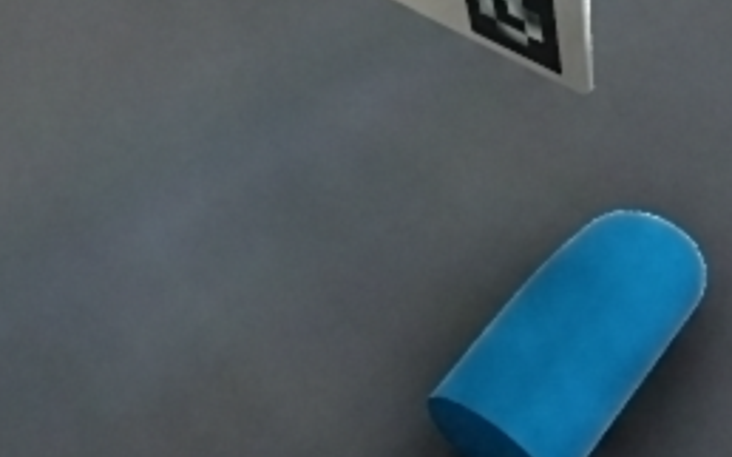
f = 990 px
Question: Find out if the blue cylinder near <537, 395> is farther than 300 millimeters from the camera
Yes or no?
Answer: No

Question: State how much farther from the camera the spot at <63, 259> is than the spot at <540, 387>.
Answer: Around 59 millimeters deeper.

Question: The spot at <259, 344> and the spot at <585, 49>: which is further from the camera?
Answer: I'd go with the spot at <259, 344>.

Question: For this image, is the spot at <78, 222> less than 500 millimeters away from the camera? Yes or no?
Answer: Yes

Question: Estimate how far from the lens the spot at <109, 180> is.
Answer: I'd estimate 251 millimeters.

